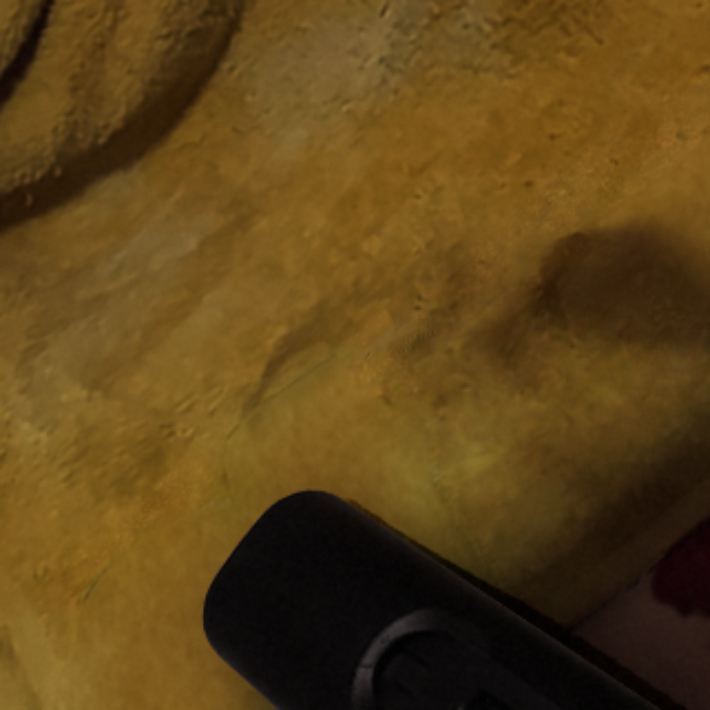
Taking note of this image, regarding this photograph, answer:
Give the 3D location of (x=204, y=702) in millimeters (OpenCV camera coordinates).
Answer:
(-35, 82, 279)

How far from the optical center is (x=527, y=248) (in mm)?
333

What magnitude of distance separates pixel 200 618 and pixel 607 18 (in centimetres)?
19.7

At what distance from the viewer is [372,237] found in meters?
0.36

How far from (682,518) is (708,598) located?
0.067 feet

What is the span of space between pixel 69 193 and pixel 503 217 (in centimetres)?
13.9

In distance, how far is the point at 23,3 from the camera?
0.36 m

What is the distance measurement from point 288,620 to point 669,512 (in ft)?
0.29

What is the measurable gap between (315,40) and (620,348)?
14.9cm

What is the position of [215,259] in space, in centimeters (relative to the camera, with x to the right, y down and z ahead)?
(-4.2, -2.9, 37.2)

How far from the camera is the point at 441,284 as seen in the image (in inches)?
13.32

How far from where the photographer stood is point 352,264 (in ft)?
1.18

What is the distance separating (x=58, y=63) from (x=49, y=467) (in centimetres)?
12.4

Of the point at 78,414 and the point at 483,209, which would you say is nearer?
the point at 78,414

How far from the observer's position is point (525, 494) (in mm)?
282

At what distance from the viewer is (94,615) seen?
1.016ft

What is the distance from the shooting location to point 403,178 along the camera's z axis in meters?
0.37

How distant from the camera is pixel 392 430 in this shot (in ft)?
0.97

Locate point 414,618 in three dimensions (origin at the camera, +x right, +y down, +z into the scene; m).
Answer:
(0.012, 0.051, 0.233)
